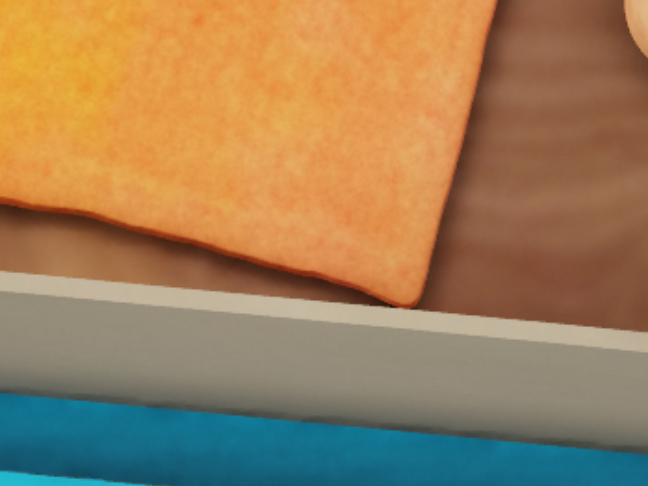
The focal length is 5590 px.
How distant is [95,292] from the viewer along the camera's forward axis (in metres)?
1.283

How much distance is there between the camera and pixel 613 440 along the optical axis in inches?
57.54

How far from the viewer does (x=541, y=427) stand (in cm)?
144.8

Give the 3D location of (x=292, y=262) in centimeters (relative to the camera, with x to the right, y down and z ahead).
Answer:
(-0.8, 0.5, 145.0)

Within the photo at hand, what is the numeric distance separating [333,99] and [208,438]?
0.329ft

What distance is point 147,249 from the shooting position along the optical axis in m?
1.457

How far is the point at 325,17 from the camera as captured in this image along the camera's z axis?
146.1 centimetres

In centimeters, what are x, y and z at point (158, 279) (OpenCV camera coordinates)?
(-4.3, 0.9, 145.6)

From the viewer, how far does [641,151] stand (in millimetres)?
1464

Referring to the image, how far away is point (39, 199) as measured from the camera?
4.763 ft

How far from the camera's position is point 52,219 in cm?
145.9

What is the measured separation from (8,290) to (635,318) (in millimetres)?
230
